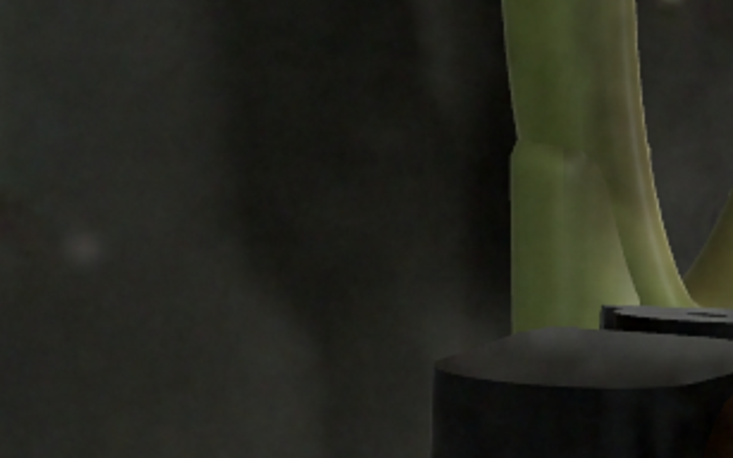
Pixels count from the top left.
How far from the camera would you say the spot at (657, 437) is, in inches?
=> 1.8 in
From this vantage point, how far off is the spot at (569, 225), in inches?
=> 3.9 in
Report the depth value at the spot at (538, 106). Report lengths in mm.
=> 98 mm
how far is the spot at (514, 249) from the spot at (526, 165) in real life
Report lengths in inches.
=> 0.3 in
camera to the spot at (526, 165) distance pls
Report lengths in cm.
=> 10.0 cm
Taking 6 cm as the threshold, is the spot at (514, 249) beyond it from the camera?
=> yes
